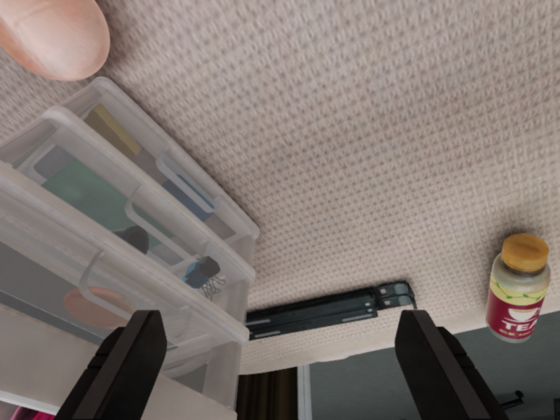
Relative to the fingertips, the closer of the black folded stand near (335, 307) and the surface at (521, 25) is the surface at (521, 25).
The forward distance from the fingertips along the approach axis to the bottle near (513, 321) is 18.8 cm.
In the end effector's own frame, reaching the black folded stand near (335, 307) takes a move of 7.9 cm right, 22.6 cm down and 23.9 cm forward.
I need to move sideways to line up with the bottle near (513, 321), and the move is 28.9 cm right.
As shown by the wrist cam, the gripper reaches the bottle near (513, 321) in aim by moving down.
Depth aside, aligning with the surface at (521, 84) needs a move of 19.2 cm right and 7.1 cm up.
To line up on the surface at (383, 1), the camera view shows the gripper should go up.
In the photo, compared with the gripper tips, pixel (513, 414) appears lower.
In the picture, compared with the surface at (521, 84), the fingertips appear lower.
